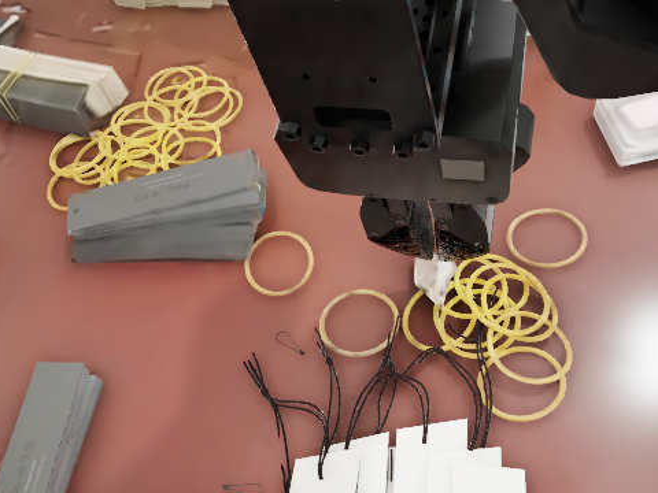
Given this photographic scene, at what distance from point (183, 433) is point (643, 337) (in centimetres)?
26.8

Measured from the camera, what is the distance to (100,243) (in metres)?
0.429

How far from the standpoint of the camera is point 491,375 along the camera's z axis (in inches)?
13.75

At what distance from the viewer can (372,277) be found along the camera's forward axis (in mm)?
395

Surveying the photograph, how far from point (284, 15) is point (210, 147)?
36.2cm

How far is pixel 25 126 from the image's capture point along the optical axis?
20.64 inches

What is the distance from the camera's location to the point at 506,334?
34.9cm

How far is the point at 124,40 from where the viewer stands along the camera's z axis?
564mm

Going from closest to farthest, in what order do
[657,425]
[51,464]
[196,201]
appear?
1. [657,425]
2. [51,464]
3. [196,201]

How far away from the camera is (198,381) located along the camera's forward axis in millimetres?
377

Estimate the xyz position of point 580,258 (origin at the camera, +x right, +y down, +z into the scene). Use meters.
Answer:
(0.154, 0.007, 0.378)

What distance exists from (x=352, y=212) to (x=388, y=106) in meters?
0.274

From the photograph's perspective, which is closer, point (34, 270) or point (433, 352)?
point (433, 352)

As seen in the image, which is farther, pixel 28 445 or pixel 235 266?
pixel 235 266

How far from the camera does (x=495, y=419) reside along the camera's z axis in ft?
1.103

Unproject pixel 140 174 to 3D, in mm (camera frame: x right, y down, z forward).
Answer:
(-142, -54, 475)

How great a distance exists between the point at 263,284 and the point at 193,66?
22.8 cm
